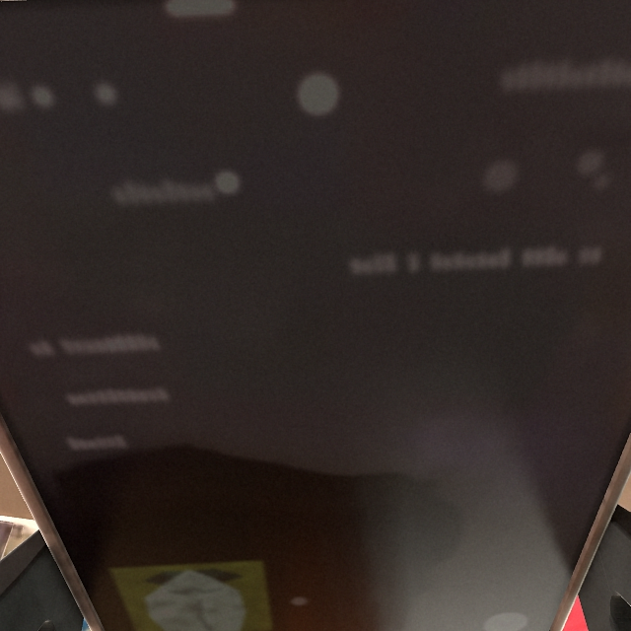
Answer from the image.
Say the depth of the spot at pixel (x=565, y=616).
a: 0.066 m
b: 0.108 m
b
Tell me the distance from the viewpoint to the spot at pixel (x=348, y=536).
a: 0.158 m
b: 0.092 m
b
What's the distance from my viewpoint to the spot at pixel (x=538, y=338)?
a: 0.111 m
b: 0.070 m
b
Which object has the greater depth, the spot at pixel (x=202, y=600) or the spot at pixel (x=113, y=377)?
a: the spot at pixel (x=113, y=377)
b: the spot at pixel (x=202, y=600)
b
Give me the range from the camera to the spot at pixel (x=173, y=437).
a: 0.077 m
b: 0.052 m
a
